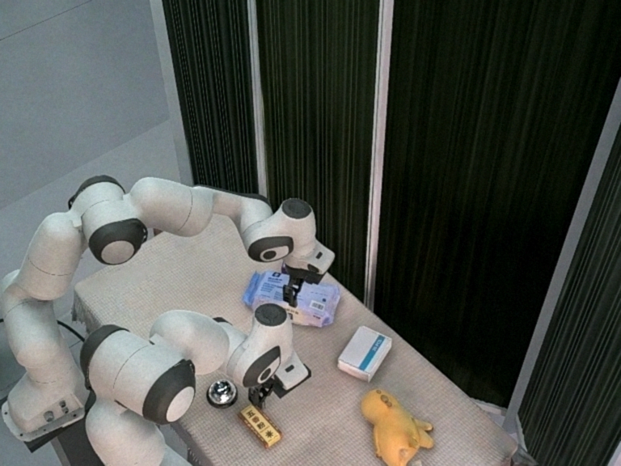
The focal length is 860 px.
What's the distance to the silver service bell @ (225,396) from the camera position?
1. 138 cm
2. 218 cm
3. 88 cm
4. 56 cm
2
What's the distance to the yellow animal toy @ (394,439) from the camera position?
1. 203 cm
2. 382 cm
1
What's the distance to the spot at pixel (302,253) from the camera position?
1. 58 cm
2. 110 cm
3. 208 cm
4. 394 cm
3
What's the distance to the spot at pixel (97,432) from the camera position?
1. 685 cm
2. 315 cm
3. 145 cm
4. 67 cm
3
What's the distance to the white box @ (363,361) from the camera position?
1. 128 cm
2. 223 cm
2
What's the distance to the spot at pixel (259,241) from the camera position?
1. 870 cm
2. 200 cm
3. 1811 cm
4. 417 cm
2
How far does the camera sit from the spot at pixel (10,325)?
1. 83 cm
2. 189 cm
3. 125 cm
2
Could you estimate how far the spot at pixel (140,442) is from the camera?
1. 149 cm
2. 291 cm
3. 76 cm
1
